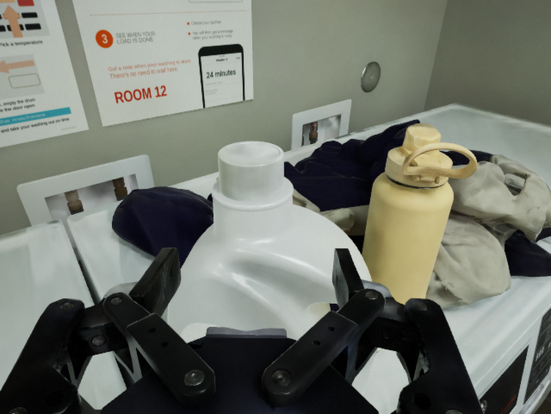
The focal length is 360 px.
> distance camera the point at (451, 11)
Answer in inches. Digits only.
55.5
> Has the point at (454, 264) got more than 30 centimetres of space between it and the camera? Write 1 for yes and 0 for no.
1
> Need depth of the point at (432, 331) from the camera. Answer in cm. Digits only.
13.2
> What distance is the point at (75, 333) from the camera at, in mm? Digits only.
142
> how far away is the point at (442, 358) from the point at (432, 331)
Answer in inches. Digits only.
0.5
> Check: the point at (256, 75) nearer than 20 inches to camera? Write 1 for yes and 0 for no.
0
